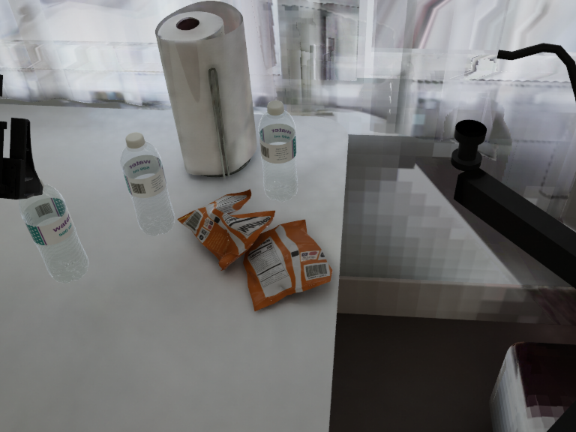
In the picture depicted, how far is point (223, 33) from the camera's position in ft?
3.337

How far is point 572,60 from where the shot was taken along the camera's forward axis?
39.0cm

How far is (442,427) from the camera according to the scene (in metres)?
1.596

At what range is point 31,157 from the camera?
78.1 centimetres

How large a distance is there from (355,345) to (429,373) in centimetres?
23.2

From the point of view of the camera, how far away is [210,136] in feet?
3.602

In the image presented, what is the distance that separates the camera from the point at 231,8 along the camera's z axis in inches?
43.55

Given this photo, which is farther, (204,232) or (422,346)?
(422,346)

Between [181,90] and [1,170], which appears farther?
[181,90]

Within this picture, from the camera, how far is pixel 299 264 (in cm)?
94.9

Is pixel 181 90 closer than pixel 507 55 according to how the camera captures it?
No

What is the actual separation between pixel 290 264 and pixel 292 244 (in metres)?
0.038

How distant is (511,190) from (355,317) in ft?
4.789

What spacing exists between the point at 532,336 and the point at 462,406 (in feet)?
1.125

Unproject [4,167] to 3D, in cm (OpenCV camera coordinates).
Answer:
(-35.2, -6.0, 75.2)

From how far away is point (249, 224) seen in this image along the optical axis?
983 millimetres

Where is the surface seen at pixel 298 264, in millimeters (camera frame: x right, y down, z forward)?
(17, 77, 949)

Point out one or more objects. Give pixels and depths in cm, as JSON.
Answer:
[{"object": "water bottle", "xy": [284, 168], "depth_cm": 104.4}, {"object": "orange snack bag", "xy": [216, 238], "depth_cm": 100.1}]
